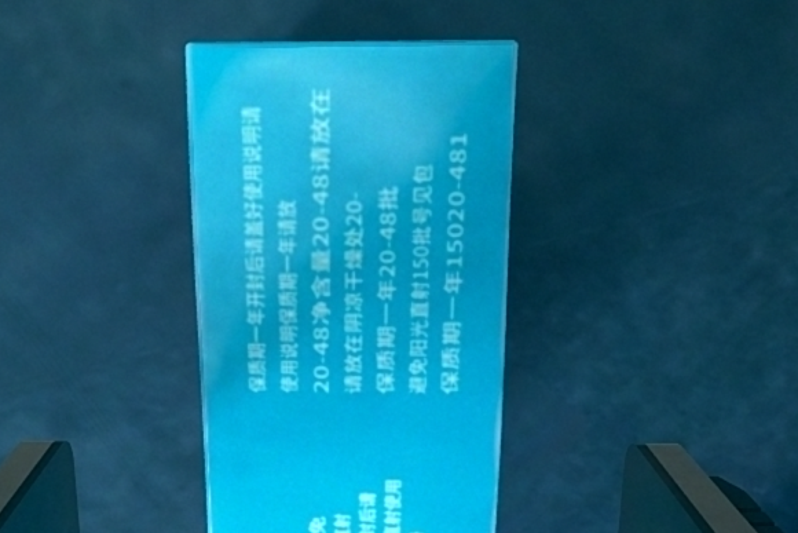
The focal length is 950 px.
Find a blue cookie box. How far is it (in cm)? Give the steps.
Pixel: (324, 353)
Endpoints: (199, 369), (503, 366)
Size in the image = √((503 − 199)² + (369 − 366)²) = 304 px
True size ≈ 5.1 cm
Depth = focal length × true size ÷ size in the image = 950 × 5.1 ÷ 304 = 15.9 cm
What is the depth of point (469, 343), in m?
0.157
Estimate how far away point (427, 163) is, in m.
0.149
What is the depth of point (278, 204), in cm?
15.2
